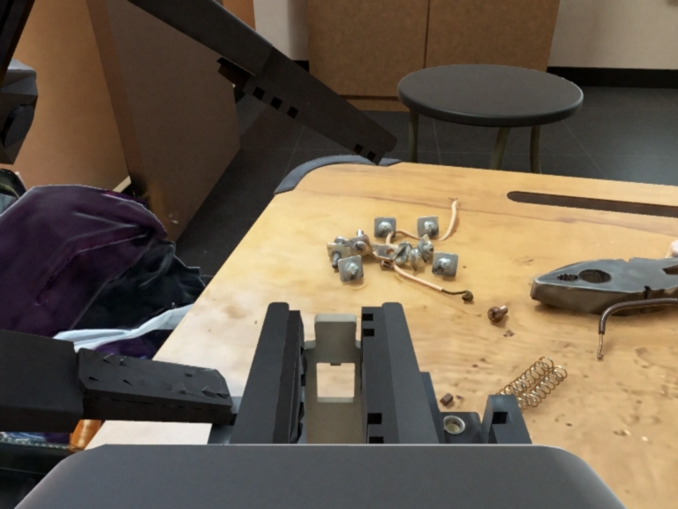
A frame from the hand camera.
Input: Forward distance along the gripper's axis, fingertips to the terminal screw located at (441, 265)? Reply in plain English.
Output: In the pointing direction, the distance still to close between the jaws and the terminal screw located at (441, 265) is 16.3 cm.
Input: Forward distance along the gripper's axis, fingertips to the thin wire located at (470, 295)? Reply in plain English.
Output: In the pointing direction, the distance still to close between the jaws and the thin wire located at (470, 295) is 14.2 cm.
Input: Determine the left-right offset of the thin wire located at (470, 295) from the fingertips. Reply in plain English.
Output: The TCP must translate sideways to align with the thin wire located at (470, 295), by 6.7 cm to the right.
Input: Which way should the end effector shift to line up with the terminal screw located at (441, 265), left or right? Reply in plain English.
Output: To center on the terminal screw located at (441, 265), the arm must translate right.
